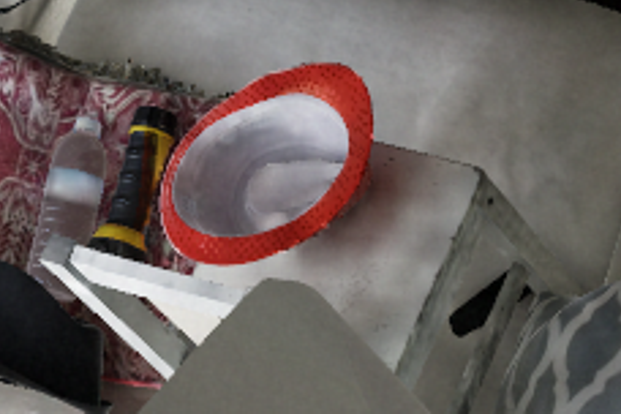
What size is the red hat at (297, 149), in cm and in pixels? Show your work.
True span ≈ 25.4 cm
Endpoints: (166, 237), (370, 101)
Span in the image = √((370 - 166)² + (237 - 101)²) = 245 px
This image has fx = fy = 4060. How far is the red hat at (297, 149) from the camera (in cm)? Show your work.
Depth = focal length × true span / span in the image = 4060 × 25.4 / 245 = 420.9 cm
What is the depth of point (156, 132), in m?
4.350
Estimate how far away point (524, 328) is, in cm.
412.3
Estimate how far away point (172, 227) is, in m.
4.062
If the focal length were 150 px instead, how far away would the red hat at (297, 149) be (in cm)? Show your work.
Depth = focal length × true span / span in the image = 150 × 25.4 / 245 = 15.6 cm
